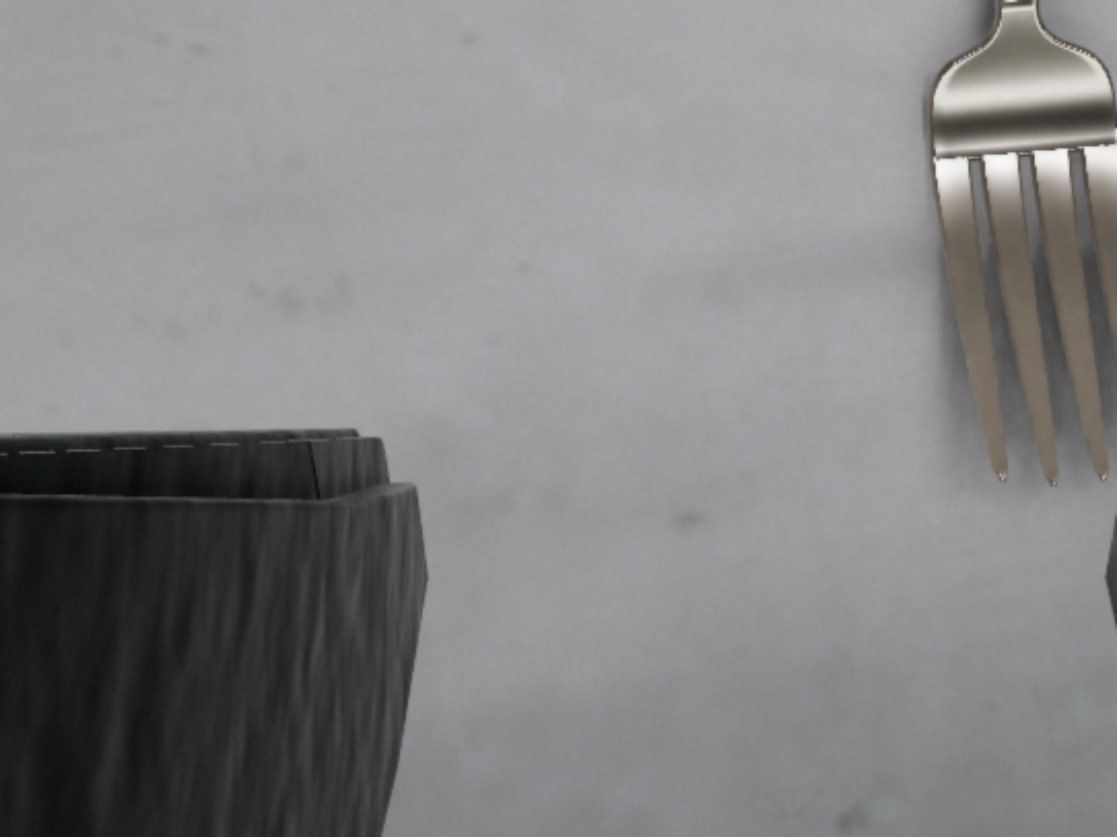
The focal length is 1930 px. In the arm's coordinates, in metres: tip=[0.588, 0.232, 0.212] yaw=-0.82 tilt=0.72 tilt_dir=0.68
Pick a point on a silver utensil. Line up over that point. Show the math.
Silver utensil: pixel (1008, 75)
Going straight down, the gripper lands at: (653, 384)
Error right in the picture ≈ 0.050 m
Error up in the picture ≈ 0.043 m
Picture right, in the arm's axes = (cos(yaw), sin(yaw)) = (cos(-0.82), sin(-0.82)) = (0.682, -0.731)
Picture up, in the arm's axes = (-sin(yaw), cos(yaw)) = (0.731, 0.682)
Move = error right × picture right + error up × picture up = 0.050 × (0.682, -0.731) + 0.043 × (0.731, 0.682) = (0.066, -0.007) m
New position = tip + move = (0.588, 0.232) + (0.066, -0.007) = (0.654, 0.225) m
Length of the move = √(0.066² + (-0.007)²) = 0.066 m
Lined up to begin with (within 0.02 m)? 0.066 ≥ 0.02, so no
